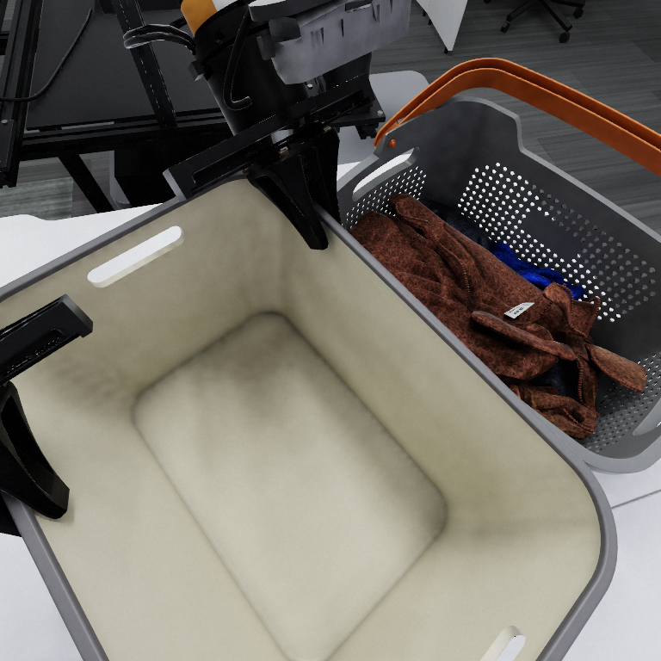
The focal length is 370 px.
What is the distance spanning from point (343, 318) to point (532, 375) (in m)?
0.205

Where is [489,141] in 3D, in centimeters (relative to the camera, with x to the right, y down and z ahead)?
(18.9, -22.4, 43.9)

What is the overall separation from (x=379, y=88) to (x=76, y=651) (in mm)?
1679

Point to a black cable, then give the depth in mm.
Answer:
[77, 40], 752 mm

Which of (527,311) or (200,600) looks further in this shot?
(527,311)

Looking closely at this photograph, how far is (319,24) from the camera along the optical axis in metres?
0.164

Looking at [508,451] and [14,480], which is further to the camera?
[508,451]

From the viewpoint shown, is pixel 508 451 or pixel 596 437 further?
pixel 596 437

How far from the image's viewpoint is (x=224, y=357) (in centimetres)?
44.0

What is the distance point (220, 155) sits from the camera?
0.729 feet

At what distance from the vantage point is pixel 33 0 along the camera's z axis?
78.1 cm

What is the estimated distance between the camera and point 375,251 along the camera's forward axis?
1.406 ft

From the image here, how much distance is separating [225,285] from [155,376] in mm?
135

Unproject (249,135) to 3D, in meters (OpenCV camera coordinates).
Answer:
(-0.049, -0.117, 0.222)

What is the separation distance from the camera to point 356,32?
17.8 cm

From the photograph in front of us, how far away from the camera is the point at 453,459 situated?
33.0 cm

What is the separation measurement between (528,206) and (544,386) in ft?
0.722

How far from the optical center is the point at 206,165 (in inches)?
8.77
